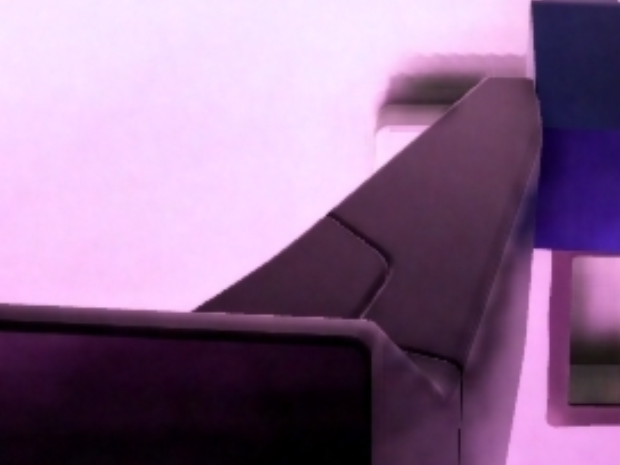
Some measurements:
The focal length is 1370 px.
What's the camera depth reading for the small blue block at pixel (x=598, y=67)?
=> 104 millimeters
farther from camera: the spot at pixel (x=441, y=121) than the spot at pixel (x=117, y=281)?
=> No
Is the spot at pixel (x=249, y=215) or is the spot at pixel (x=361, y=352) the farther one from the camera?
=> The spot at pixel (x=249, y=215)
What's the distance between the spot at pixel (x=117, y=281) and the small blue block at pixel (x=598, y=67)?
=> 80 millimeters
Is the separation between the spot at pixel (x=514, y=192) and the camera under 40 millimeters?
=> No
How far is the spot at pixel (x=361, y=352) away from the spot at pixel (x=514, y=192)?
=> 46 millimeters
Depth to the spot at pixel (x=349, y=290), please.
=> 69 millimeters
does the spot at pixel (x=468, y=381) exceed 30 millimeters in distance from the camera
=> Yes
